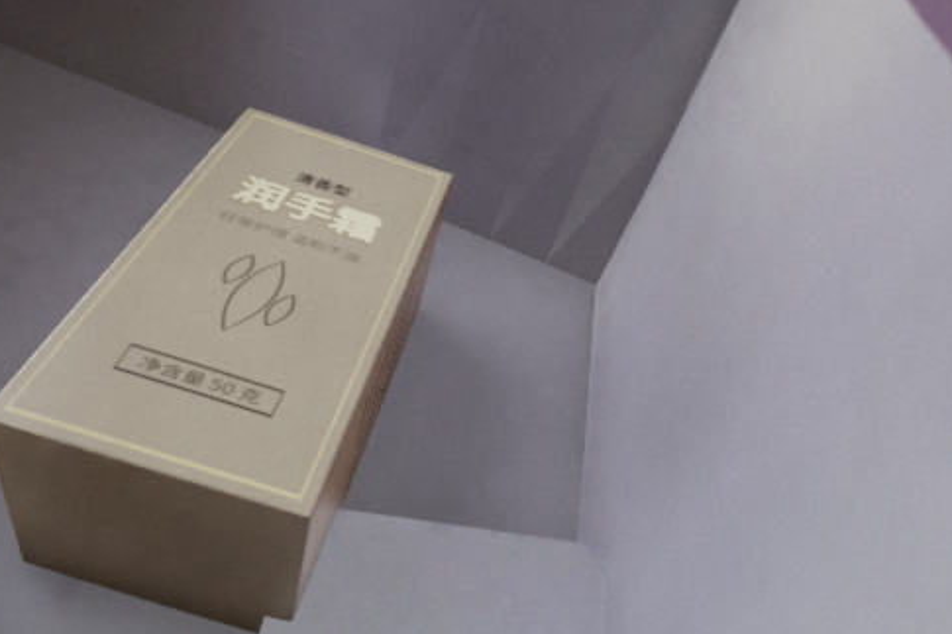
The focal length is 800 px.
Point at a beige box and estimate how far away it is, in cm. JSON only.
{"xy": [281, 354], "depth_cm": 13.7}
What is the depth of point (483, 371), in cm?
20.7
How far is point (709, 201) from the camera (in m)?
0.172
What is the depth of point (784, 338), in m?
0.124
